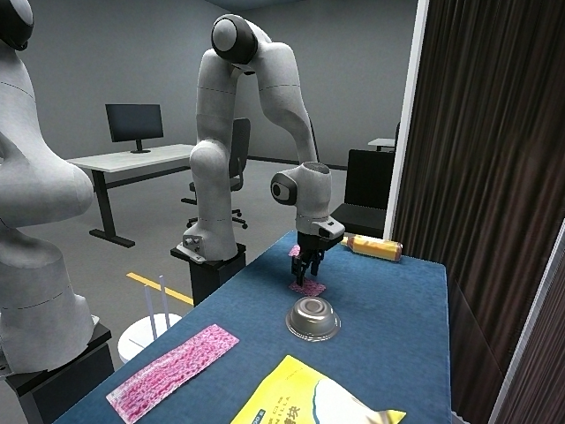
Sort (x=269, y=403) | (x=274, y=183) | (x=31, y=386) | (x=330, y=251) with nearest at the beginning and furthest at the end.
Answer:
(x=269, y=403) < (x=31, y=386) < (x=274, y=183) < (x=330, y=251)

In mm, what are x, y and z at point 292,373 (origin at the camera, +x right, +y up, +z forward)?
(19, -307, 552)

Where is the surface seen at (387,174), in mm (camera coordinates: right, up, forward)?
(771, 277, 2137)

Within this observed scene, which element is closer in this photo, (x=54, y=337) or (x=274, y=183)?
(x=54, y=337)

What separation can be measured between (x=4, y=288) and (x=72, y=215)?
0.532 ft

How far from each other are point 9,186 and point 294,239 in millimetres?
859

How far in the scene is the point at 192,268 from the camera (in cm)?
101.0

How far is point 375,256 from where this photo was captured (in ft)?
3.39

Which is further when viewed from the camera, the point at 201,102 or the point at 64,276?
the point at 201,102

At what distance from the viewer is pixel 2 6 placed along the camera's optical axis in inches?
18.59

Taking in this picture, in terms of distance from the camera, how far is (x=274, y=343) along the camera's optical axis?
65.4 cm

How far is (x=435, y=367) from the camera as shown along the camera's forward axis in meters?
0.60

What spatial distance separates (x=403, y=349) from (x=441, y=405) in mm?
128

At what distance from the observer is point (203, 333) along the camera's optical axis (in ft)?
2.21

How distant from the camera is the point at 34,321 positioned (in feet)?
1.76

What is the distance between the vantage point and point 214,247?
948 millimetres

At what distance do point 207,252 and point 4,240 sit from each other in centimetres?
51.0
